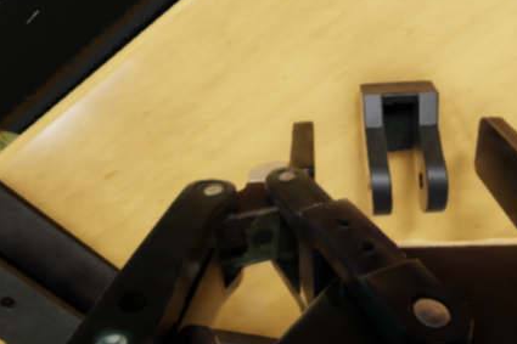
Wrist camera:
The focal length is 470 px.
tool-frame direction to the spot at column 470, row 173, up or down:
Down
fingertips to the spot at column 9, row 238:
171 millimeters
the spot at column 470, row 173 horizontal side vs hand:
Right
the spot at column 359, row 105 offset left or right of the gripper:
Left 10 millimeters
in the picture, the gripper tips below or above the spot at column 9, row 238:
Above
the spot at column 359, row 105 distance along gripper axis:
22 millimeters
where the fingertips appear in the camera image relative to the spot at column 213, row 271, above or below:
Above
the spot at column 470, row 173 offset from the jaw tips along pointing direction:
21 millimeters
